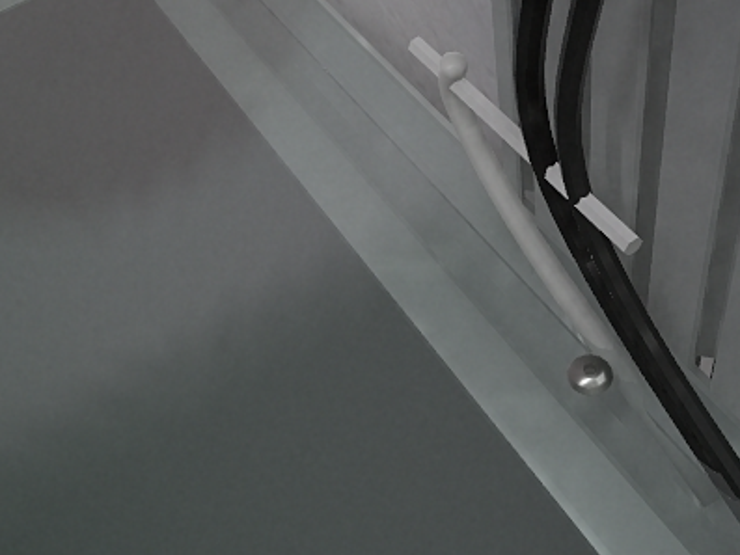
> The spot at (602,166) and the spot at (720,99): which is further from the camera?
The spot at (602,166).
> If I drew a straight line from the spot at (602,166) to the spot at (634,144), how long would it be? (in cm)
1.6cm.
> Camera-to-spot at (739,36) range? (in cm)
14.5cm.
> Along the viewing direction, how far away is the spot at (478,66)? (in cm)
28.5cm.
